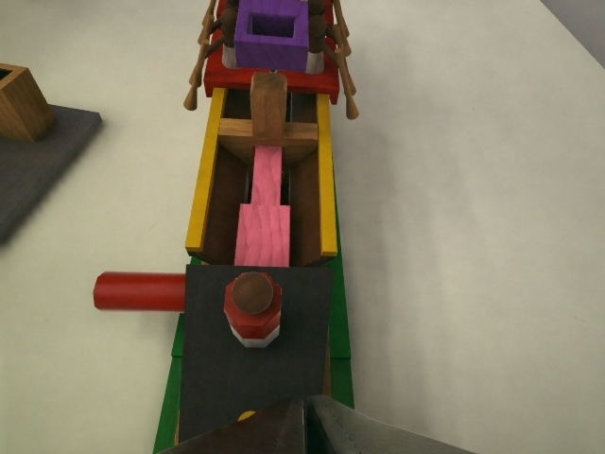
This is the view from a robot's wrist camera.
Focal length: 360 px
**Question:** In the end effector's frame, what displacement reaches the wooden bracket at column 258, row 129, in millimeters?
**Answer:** left 19, up 41, forward 97

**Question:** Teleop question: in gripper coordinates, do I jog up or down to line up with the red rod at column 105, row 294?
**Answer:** down

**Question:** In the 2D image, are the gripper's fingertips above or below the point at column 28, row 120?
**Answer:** below

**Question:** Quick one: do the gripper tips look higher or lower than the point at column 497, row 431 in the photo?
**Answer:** higher

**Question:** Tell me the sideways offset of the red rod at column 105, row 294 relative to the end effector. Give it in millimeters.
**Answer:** left 81

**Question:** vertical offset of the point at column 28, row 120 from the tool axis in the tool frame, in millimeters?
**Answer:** up 33

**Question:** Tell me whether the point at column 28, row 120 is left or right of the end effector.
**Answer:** left

